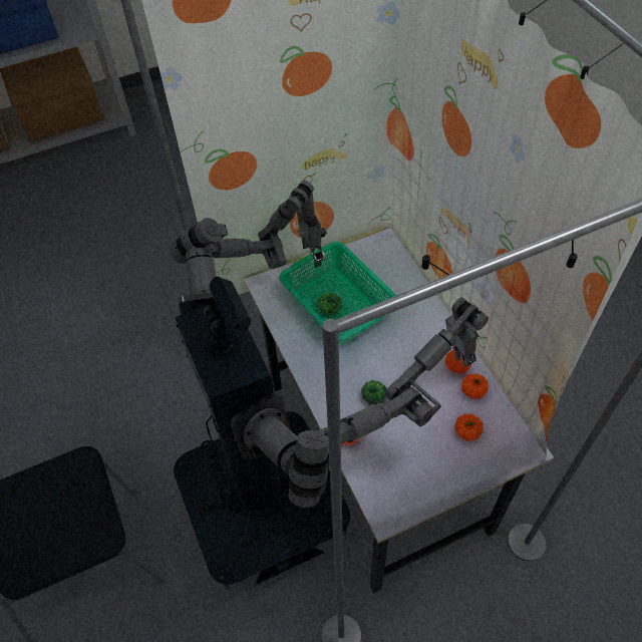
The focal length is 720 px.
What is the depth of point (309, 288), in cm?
252.9
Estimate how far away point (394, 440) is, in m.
2.188
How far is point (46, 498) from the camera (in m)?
2.407
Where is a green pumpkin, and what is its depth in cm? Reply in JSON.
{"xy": [331, 306], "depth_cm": 241.9}
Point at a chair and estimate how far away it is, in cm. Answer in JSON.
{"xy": [73, 493], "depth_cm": 241.4}
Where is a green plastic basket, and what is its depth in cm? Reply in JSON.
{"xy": [337, 248], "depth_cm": 251.9}
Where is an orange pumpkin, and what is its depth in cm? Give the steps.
Position in the image: (469, 384)
Opposite edges: (461, 386), (488, 386)
Size in pixels = 488 - 461 = 27 px
Physical size ≈ 8.3 cm
Depth = focal length · physical size / size in pixels = 720 · 8.3 / 27 = 221.3 cm
